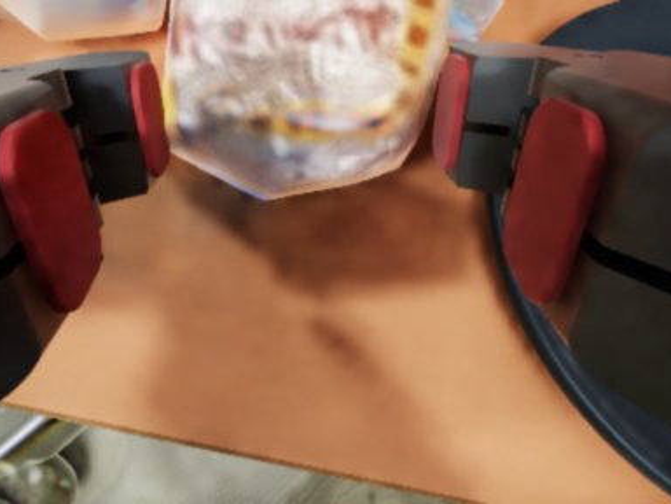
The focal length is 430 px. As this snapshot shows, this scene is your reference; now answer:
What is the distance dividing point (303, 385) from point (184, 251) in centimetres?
7.5

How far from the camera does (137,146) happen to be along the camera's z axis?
12.5 cm

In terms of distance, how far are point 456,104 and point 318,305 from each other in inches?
3.69

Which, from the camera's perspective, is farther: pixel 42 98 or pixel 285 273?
pixel 285 273

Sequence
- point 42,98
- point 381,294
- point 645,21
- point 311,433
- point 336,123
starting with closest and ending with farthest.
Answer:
point 42,98 → point 336,123 → point 311,433 → point 381,294 → point 645,21

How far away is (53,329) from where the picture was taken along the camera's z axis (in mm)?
72

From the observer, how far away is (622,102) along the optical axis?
0.064 meters

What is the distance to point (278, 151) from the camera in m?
0.148

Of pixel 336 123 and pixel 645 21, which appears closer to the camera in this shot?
pixel 336 123

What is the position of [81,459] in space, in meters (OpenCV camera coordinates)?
(-0.201, 0.163, 0.324)

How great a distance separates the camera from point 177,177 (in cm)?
18.8

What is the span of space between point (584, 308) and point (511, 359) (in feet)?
0.422

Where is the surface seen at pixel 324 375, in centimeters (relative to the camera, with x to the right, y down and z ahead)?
(-0.5, 4.9, 17.3)

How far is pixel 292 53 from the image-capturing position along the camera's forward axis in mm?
138

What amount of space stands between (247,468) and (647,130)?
36.0 centimetres

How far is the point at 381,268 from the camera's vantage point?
0.627 feet

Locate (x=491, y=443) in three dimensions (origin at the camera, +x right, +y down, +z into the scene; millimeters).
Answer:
(61, 76, 176)

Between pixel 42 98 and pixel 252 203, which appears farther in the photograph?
pixel 252 203

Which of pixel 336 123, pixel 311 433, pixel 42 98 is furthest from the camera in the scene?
pixel 311 433

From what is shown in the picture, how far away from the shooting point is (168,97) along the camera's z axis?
0.147 metres

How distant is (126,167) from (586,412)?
18.1cm

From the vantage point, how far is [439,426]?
6.89 inches

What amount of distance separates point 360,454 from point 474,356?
0.204 ft
